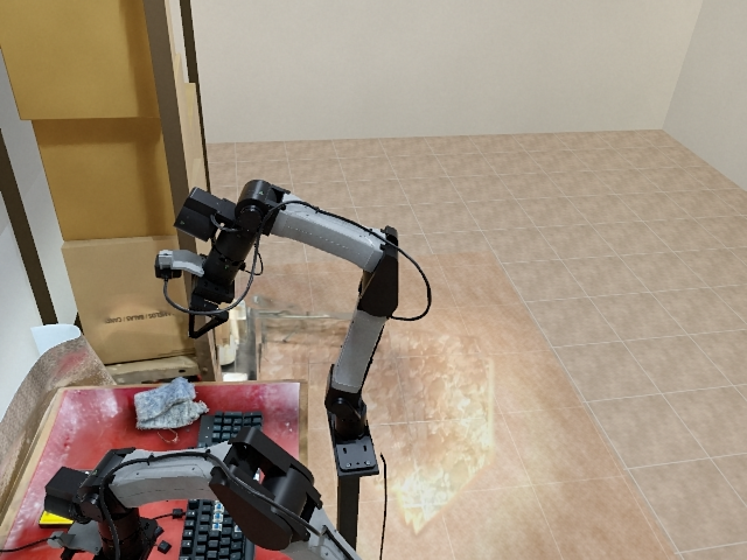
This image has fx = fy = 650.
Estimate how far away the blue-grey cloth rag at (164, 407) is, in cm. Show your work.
True size: about 12.4 cm
Edge pixels: (136, 418), (195, 396)
Size in pixels = sqrt((195 - 136)^2 + (418 - 396)^2) = 63 px
Distance = focal length * true size / size in pixels = 650 * 12.4 / 63 = 127.9 cm
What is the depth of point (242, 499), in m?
0.755
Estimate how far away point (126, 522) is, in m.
0.917
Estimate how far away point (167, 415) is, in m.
1.346
